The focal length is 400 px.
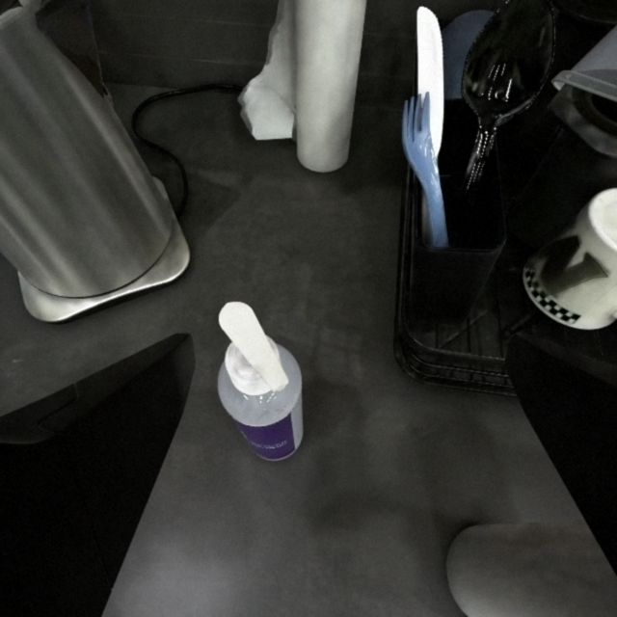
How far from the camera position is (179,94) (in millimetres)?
566

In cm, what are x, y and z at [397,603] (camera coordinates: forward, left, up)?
(29.0, -6.4, -21.2)

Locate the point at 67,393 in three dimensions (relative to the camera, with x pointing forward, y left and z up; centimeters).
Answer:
(7.3, 4.3, -1.5)

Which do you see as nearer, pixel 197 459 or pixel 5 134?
pixel 5 134

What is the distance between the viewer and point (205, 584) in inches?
11.62

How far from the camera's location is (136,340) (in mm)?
389

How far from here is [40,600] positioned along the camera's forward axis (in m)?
0.058

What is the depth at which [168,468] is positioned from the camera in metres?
0.334

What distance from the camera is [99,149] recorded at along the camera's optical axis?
0.304m

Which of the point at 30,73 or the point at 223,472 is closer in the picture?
the point at 30,73

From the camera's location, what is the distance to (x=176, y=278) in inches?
16.30

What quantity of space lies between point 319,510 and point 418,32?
35.0cm

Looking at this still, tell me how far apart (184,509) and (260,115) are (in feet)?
1.338

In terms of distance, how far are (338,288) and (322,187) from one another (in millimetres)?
144

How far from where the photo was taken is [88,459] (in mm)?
67

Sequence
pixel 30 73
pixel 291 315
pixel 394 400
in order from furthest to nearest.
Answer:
1. pixel 291 315
2. pixel 394 400
3. pixel 30 73

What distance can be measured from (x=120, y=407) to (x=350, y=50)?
0.407 m
